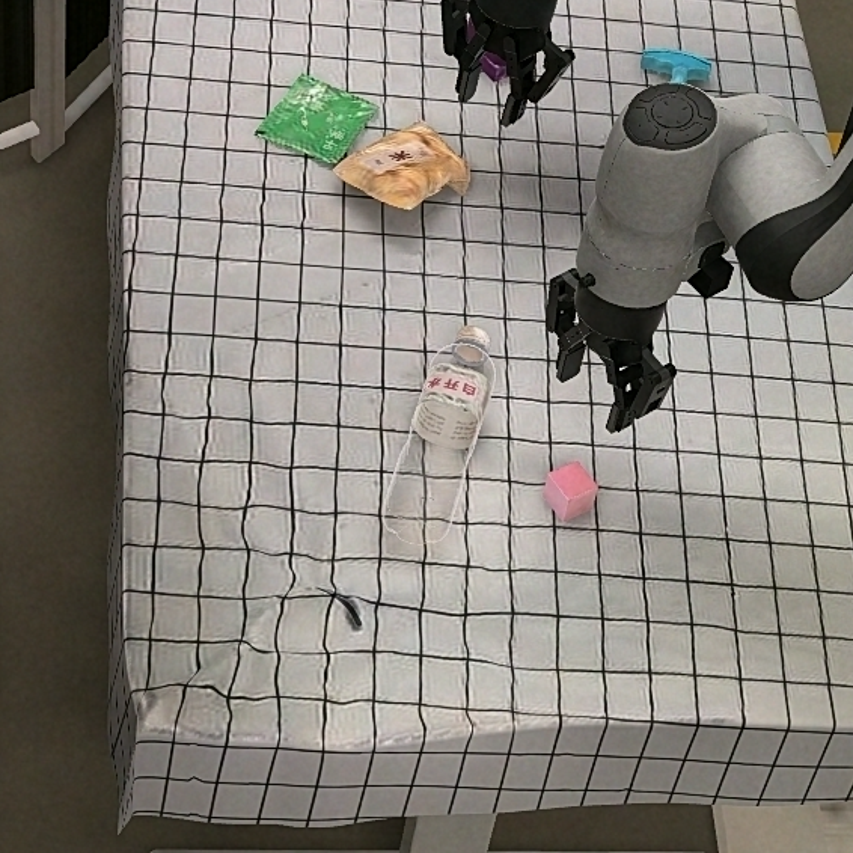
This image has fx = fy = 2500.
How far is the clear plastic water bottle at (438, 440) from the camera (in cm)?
215.9
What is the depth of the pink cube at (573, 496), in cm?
226.4
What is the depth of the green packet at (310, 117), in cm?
255.8
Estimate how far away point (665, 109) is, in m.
1.90
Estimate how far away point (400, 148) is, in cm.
239.1
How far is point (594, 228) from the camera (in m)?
1.97
